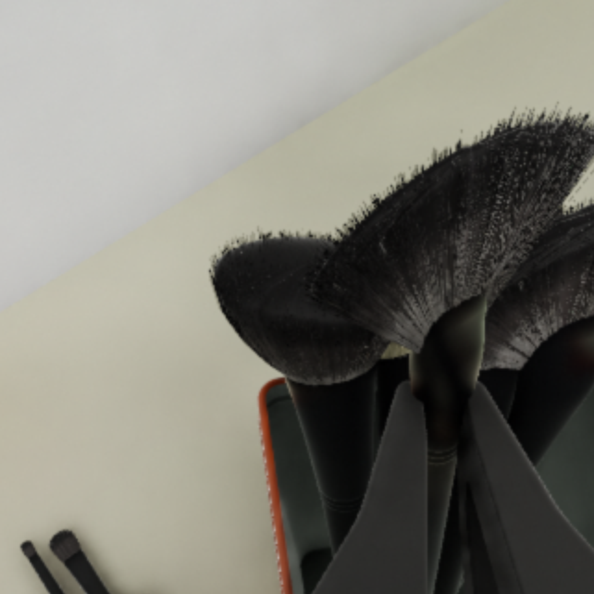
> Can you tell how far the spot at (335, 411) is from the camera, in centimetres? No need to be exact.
The spot at (335, 411) sits about 17cm away.
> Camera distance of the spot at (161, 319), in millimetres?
I'd say 362mm.
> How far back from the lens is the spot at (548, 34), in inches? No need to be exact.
Depth: 18in.
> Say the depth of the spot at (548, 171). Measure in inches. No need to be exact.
3in or so.
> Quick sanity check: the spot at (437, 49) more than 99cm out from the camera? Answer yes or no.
No.
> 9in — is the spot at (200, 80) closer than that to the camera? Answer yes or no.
No.
